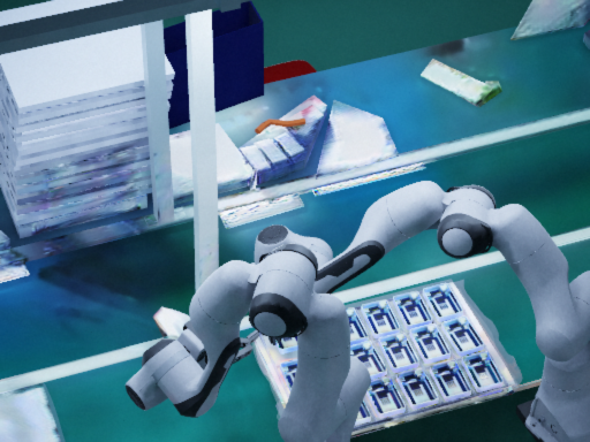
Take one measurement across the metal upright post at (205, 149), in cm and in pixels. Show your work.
Real size ≈ 5.6 cm
Edge pixels: (191, 150), (216, 149)
Apparent size = √((216 - 191)² + (150 - 149)²) = 25 px
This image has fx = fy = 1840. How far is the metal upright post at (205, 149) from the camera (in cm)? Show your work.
Distance = focal length × real size / apparent size = 1840 × 5.6 / 25 = 412.2 cm
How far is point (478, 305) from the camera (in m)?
4.62
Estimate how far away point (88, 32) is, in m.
3.58
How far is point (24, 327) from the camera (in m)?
4.57
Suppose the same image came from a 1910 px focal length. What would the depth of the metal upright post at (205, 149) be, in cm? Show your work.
Distance = focal length × real size / apparent size = 1910 × 5.6 / 25 = 427.8 cm
